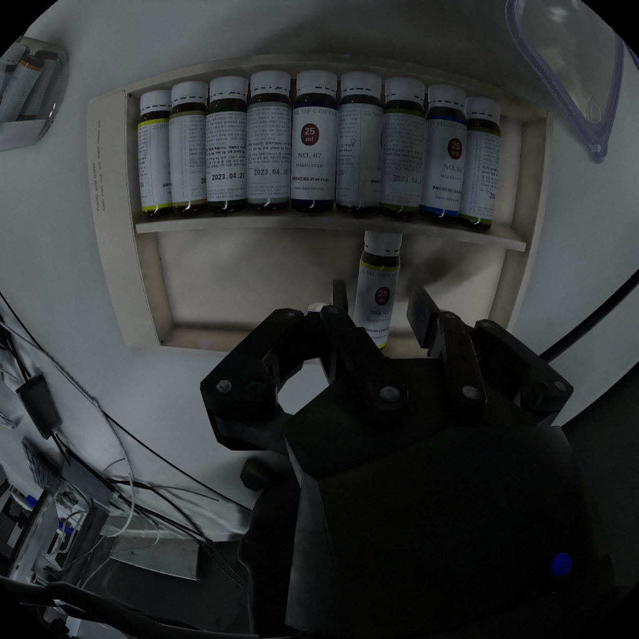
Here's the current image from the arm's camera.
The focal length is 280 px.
> Would you say the small bottle at column 384, row 272 sits under 24 cm away from the camera? Answer yes or no.
Yes
> Given the clear plastic container at column 582, row 133 and the power brick at column 36, row 387, return the one closer to the camera.
clear plastic container
> checking depth order, the point at column 309, row 495 or the point at column 467, row 323 nearer the camera?
point at column 309, row 495
> Tell me how far into the scene the point at column 564, row 232 sits, measured from the camera. I need it in centimetres.
15.5
